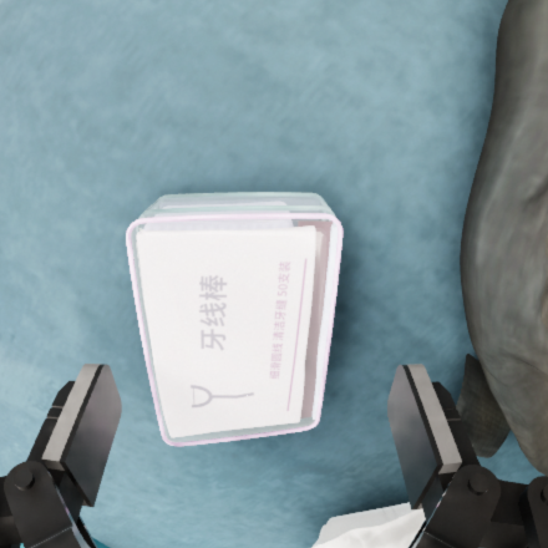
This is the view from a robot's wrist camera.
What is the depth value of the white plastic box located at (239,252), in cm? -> 11.5 cm or so.
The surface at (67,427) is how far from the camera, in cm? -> 8.5 cm from the camera.
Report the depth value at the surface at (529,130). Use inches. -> That's 3.7 in.
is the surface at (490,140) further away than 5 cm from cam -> yep
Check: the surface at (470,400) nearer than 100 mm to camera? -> nope
